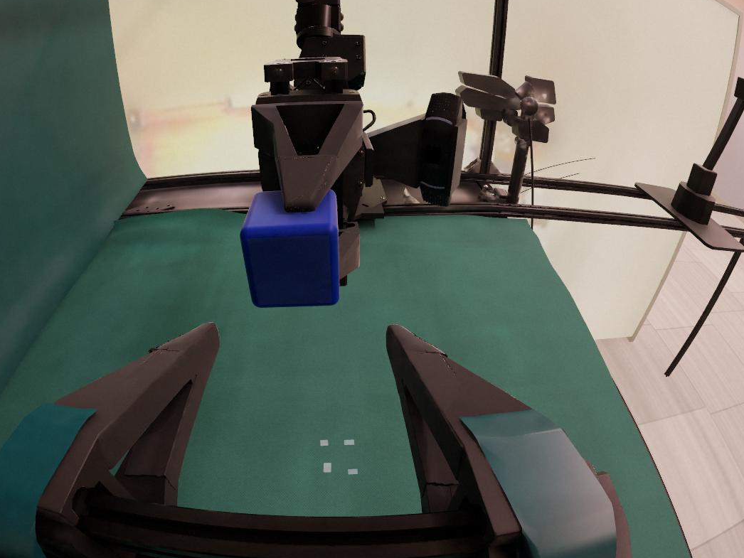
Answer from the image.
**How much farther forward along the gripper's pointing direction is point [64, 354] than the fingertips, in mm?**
Depth-wise, along the approach, point [64, 354] lies in front of the fingers by 167 millimetres.

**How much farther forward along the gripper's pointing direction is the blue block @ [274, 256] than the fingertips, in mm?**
Depth-wise, along the approach, the blue block @ [274, 256] lies in front of the fingers by 31 millimetres.

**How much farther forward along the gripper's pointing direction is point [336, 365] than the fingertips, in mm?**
Depth-wise, along the approach, point [336, 365] lies in front of the fingers by 165 millimetres.

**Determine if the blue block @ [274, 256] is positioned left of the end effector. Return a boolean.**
True

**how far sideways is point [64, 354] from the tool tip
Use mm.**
To be in line with point [64, 354], the fingertips should slide 308 millimetres left.

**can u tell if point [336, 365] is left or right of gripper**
To reach point [336, 365], the hand has to go right.

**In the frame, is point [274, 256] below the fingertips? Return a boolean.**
False.

